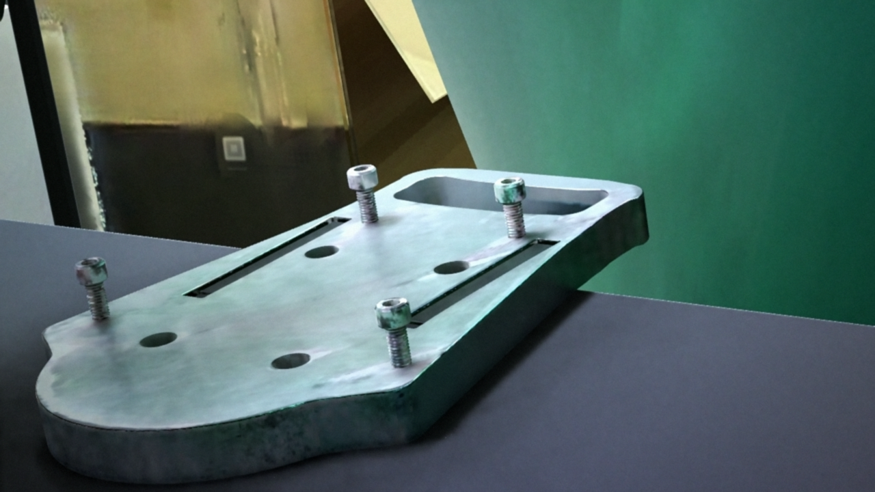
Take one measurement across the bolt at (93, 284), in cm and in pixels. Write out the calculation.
Physical size ≈ 2.6 cm
Edges: (88, 258), (101, 319)
Size in the image = √((101 - 88)² + (319 - 258)²) = 62 px
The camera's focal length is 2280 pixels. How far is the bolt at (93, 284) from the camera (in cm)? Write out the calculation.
Distance = focal length × physical size / size in the image = 2280 × 2.6 / 62 = 95.6 cm
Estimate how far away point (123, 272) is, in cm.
104.9
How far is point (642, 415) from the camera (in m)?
0.808
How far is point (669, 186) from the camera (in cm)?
104.3
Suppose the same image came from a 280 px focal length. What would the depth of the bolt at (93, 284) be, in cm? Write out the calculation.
Distance = focal length × physical size / size in the image = 280 × 2.6 / 62 = 11.7 cm
